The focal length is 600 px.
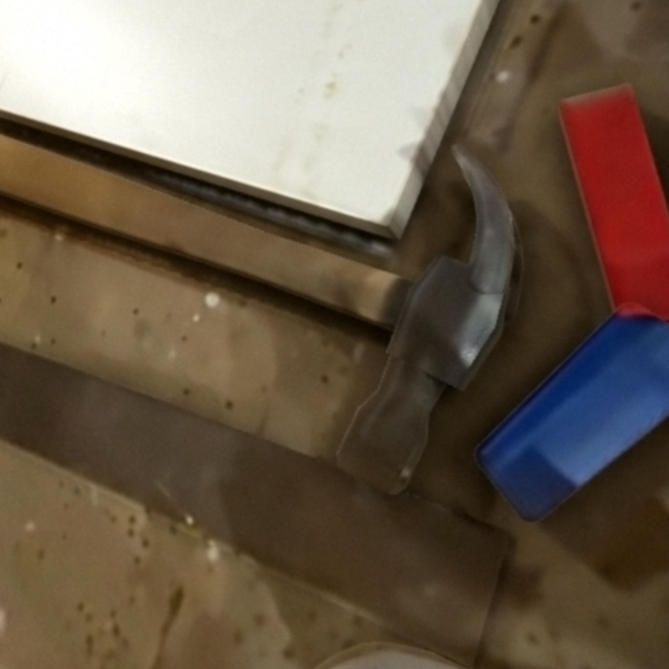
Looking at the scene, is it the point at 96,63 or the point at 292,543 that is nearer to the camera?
the point at 292,543

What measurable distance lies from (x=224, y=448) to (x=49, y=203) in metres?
0.168

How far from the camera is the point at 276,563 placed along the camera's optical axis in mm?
263

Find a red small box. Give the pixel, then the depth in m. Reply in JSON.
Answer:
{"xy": [623, 197], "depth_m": 0.229}

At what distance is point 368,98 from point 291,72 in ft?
0.143

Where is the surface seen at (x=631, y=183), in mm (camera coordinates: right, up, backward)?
(109, 56, -229)

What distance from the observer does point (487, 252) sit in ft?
0.746

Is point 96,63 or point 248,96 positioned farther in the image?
point 96,63

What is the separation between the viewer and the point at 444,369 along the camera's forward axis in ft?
0.747

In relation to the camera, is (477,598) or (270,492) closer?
(477,598)

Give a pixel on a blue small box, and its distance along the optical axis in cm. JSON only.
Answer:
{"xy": [625, 364], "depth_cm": 21.2}

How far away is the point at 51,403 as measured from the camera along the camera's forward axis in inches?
12.63

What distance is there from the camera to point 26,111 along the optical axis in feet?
1.125

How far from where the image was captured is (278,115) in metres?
0.280

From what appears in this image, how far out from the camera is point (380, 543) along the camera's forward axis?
249mm

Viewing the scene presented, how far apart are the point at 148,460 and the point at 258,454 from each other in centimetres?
6.1

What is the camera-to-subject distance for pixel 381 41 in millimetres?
267

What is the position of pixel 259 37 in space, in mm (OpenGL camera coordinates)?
(-37, 145, -292)

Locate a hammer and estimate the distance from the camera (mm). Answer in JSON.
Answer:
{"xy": [437, 318], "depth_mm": 231}

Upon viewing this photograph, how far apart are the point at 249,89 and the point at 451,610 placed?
246 mm
